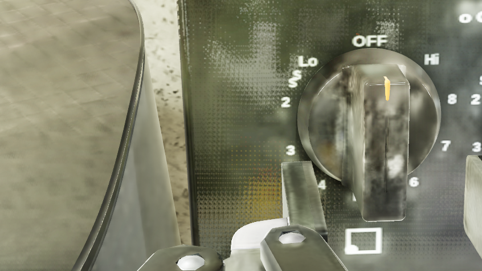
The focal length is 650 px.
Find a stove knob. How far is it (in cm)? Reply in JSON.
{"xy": [394, 118], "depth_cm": 20.7}
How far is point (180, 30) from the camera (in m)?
0.237
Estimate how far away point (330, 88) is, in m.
0.232
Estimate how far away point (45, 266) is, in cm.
16.0
